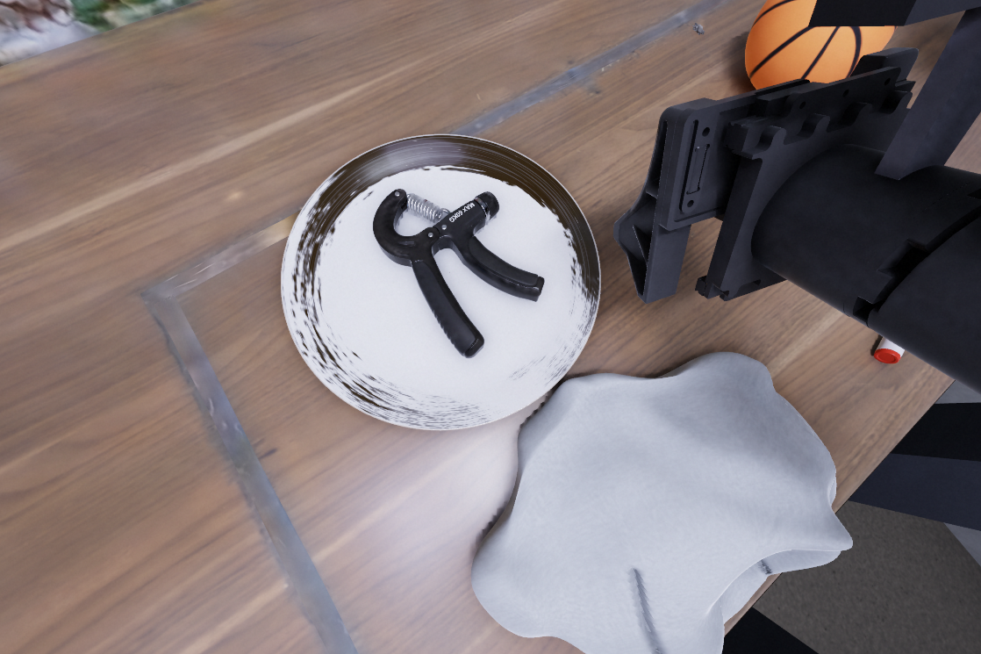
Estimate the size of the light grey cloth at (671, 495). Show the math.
Real size: about 24.9 cm
Endpoints: (516, 633), (783, 397)
Size in pixels = sqrt((783 - 516)^2 + (633 - 397)^2) = 356 px
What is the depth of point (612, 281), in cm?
31.1
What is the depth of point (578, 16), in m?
0.392
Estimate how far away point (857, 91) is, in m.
0.133
